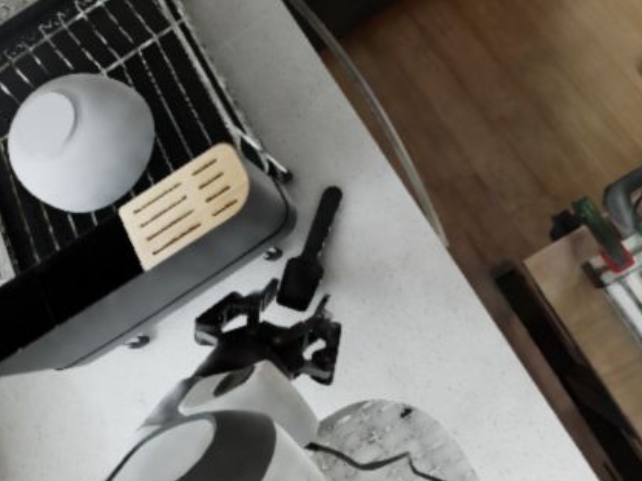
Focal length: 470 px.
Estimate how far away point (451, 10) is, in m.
1.61
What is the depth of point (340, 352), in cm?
52.8
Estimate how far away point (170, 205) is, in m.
0.39
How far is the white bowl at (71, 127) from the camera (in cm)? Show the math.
Physical size ≈ 14.5 cm
Edge pixels: (49, 203), (111, 78)
Size in the image = sqrt((111 - 49)^2 + (203 - 78)^2) = 140 px
Depth = focal length * physical size / size in the image = 470 * 14.5 / 140 = 48.7 cm
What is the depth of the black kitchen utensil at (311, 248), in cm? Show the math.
Physical size ≈ 14.9 cm
Edge pixels: (291, 308), (332, 186)
Size in the image = sqrt((332 - 291)^2 + (308 - 186)^2) = 129 px
Depth = focal length * physical size / size in the image = 470 * 14.9 / 129 = 54.3 cm
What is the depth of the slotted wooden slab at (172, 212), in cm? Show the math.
Physical size ≈ 11.0 cm
Edge pixels: (131, 240), (243, 167)
Size in the image = sqrt((243 - 131)^2 + (240 - 167)^2) = 134 px
Depth = focal length * physical size / size in the image = 470 * 11.0 / 134 = 38.6 cm
